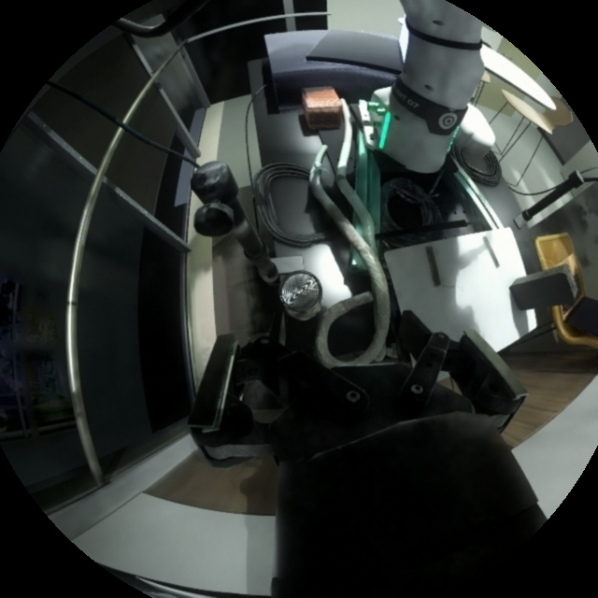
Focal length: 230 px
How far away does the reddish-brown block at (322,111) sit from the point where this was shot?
358 mm

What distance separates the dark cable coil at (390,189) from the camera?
349 mm

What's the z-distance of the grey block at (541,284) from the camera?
205 mm

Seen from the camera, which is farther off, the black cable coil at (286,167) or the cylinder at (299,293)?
the black cable coil

